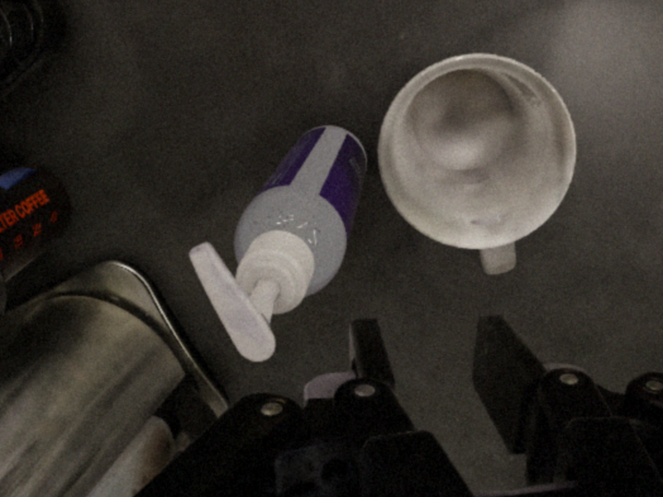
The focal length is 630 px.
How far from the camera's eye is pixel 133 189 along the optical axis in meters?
0.41

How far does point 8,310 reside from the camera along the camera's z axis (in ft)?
1.53

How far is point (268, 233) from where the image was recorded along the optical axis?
237 mm

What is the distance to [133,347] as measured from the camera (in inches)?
15.79

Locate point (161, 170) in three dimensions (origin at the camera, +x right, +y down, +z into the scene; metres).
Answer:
(-0.113, -0.052, 0.403)

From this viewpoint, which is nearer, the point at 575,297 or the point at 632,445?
the point at 632,445

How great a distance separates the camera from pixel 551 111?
0.28m

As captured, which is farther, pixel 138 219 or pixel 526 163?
pixel 138 219

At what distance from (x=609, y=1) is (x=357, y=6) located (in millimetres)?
152

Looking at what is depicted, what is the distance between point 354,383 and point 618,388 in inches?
14.84

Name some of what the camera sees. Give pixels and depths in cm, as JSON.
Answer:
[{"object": "dark coffee maker", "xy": [5, 225], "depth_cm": 34.6}, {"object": "purple pump bottle", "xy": [311, 209], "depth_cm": 24.6}, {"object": "white mug", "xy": [439, 165], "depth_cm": 36.8}]

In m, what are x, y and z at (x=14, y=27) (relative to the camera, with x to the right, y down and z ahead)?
(-0.211, -0.149, 0.364)

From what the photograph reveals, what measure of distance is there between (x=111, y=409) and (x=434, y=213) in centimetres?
22.4

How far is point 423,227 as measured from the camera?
0.970 feet

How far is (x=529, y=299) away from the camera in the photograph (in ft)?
1.33

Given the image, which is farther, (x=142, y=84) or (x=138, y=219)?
(x=138, y=219)

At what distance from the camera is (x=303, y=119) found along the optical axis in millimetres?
379

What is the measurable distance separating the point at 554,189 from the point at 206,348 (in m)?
0.28
